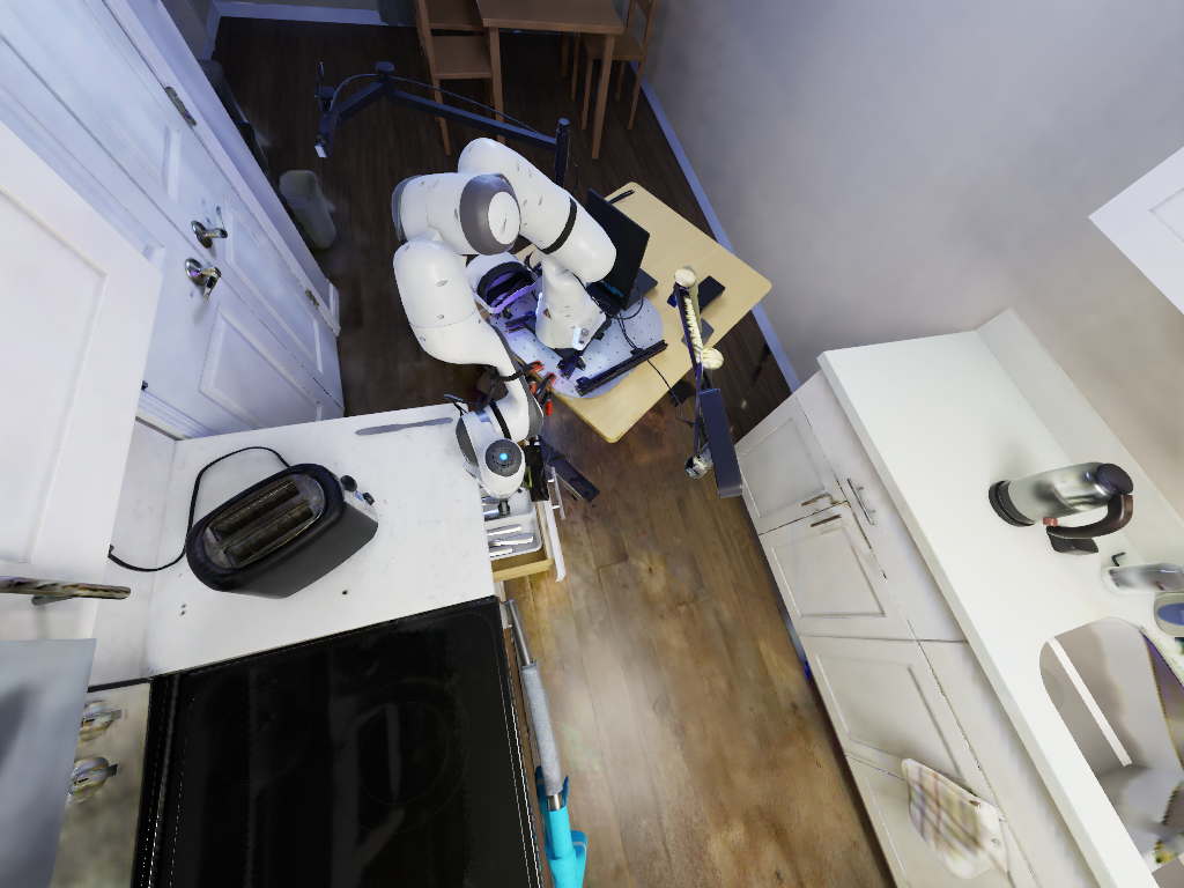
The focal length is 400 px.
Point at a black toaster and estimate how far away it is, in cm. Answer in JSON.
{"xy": [291, 513], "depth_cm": 71.2}
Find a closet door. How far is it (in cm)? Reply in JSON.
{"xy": [165, 143], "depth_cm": 106.9}
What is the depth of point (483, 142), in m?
0.626
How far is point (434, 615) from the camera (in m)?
0.842
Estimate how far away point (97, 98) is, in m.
0.861
